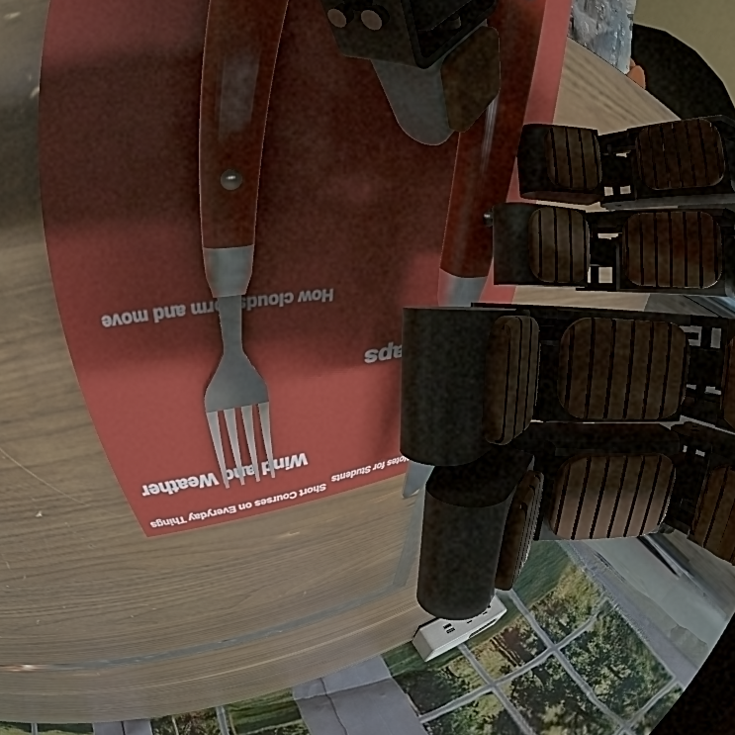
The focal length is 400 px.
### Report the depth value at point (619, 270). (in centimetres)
~8.2 centimetres

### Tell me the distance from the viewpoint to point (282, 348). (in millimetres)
~127 millimetres

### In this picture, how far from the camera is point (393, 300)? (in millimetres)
~136 millimetres

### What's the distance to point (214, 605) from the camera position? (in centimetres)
~25.3 centimetres

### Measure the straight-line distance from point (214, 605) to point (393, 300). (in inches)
~10.6 inches

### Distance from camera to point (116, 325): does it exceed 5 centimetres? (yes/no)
yes

